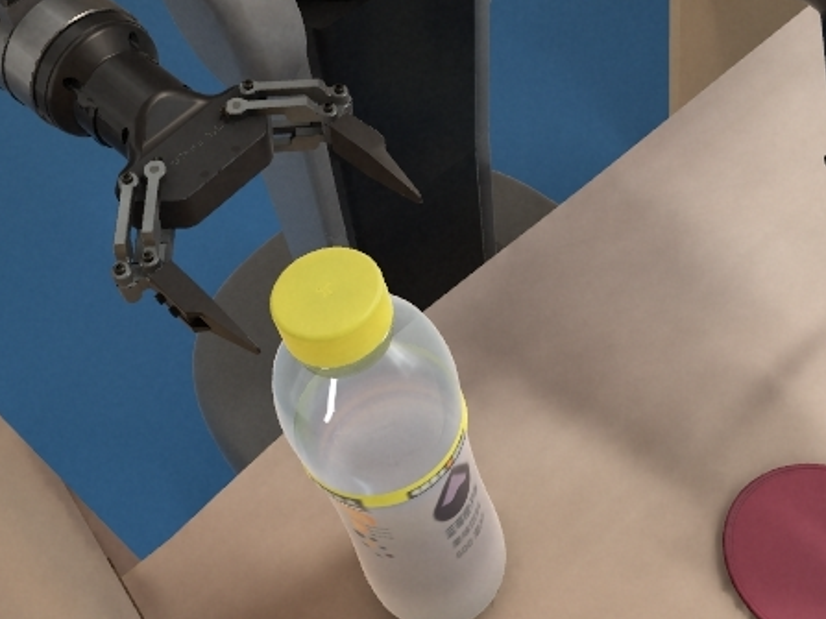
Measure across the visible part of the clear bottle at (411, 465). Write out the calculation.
Real span ≈ 5.9 cm
Opposite edges: (330, 501), (469, 440)
Span in pixels = sqrt((469 - 330)^2 + (501 - 440)^2) = 152 px
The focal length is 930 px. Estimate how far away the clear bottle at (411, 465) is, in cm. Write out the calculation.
Distance from the camera = focal length * real span / span in pixels = 930 * 5.9 / 152 = 36.1 cm
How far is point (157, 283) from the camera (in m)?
0.413
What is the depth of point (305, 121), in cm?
46.8
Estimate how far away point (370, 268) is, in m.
0.317
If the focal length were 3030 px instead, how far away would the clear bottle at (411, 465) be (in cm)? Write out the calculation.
Distance from the camera = focal length * real span / span in pixels = 3030 * 5.9 / 152 = 117.6 cm
